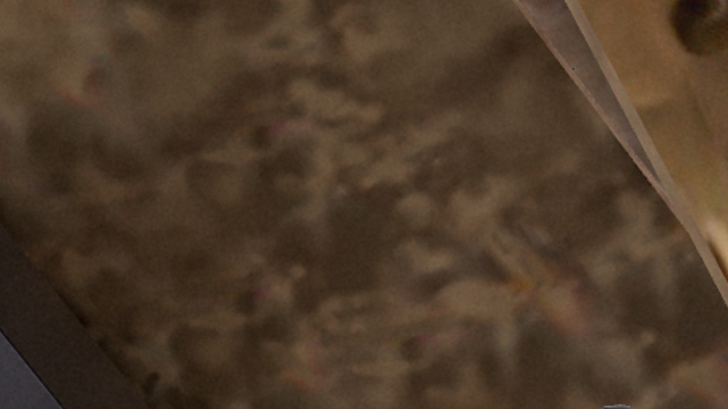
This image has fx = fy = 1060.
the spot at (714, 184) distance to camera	31.4 centimetres.
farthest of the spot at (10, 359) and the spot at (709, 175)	The spot at (10, 359).
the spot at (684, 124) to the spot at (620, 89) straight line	2.1 centimetres.
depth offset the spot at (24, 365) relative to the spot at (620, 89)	50.3 centimetres.
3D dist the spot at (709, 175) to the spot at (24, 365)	63.9 centimetres.
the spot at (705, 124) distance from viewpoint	31.5 centimetres.
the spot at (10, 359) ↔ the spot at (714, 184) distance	64.5 centimetres.
